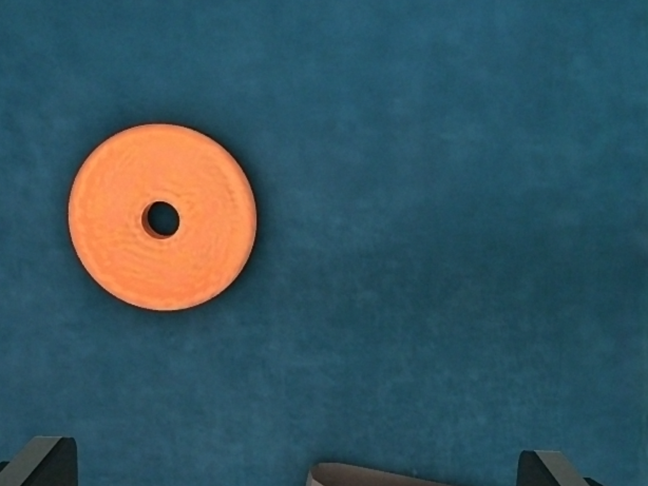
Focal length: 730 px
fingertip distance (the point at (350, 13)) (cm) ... 24.3
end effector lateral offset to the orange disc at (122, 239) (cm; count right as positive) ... -8.3
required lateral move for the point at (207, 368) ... left
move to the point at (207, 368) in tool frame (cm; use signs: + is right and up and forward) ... -4.8, -4.2, +21.1
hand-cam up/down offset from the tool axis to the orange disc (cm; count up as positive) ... +2.4
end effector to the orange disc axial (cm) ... 19.7
